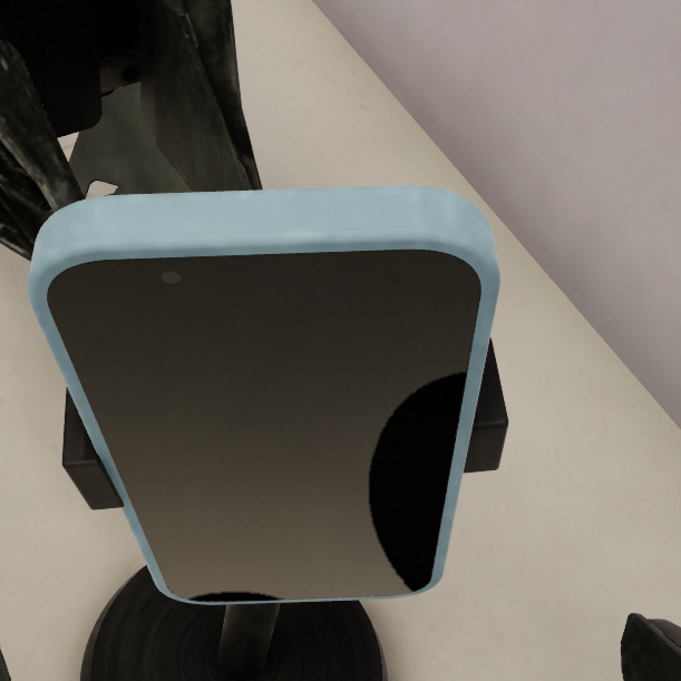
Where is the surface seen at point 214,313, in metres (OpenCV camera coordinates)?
(-0.020, -0.004, 0.157)

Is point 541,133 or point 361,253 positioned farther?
point 541,133

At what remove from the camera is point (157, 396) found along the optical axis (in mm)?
177

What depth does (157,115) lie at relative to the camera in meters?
0.299

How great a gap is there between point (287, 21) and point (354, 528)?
53.7cm

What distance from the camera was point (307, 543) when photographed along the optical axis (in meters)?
0.234

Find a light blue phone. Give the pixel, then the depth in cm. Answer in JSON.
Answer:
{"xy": [217, 385], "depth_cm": 17.5}

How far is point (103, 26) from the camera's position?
1.013ft

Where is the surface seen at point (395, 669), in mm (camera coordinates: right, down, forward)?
(21, 129, 385)

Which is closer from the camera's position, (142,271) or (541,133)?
(142,271)

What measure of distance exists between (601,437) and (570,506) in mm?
48

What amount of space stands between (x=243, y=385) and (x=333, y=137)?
45.3 centimetres

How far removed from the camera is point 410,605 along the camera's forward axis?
1.326ft

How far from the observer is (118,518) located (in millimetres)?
407

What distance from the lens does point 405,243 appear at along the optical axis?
0.145m

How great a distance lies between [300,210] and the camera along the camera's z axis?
0.146 metres

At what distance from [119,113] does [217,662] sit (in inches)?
10.04

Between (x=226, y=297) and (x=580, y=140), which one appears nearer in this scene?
(x=226, y=297)
